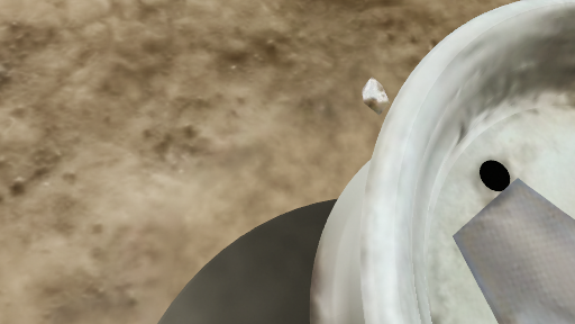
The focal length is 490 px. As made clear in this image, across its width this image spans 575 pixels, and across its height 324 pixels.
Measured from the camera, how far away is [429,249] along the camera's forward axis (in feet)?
0.506

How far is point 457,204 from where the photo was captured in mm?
162

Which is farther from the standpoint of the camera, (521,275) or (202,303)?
(202,303)

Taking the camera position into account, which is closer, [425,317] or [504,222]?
[425,317]

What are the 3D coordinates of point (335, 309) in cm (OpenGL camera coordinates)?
(1.8, -5.6, -18.6)

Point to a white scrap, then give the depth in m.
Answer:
[375, 96], 0.525 m

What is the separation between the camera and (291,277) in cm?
20.9

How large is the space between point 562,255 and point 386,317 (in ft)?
0.265

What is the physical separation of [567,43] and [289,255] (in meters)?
0.136

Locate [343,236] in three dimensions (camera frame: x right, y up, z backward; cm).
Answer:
(2.2, -3.0, -19.8)

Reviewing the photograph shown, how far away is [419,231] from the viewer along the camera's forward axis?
0.460 ft

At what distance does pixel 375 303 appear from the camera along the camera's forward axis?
114 millimetres

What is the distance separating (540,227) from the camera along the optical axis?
0.531ft

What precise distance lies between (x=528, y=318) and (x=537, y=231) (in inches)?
1.19

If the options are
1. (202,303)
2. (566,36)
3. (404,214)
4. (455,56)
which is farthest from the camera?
(202,303)

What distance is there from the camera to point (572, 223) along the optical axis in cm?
16.4

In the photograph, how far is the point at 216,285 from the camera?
0.666ft

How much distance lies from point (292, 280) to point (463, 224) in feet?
0.262
